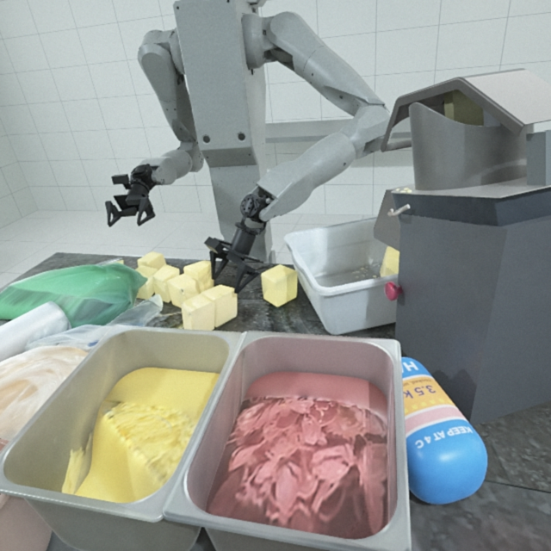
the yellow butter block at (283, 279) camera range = 111.6 cm
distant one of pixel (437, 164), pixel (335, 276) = pixel (335, 276)
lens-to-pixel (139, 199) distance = 120.6 cm
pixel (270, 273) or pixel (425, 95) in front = pixel (425, 95)
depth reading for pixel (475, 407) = 70.9 cm
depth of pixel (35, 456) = 59.2 cm
